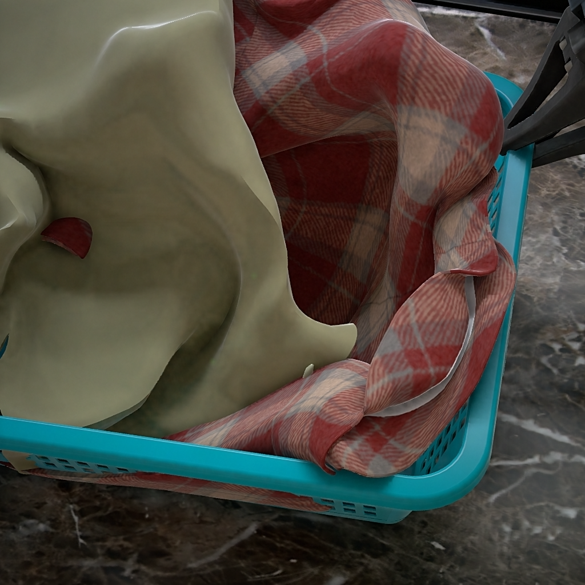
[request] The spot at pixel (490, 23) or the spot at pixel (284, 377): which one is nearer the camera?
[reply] spot at pixel (284, 377)
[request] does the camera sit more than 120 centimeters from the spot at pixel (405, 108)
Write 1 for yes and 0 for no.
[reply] 0
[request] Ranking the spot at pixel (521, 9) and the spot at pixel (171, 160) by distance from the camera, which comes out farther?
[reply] spot at pixel (521, 9)
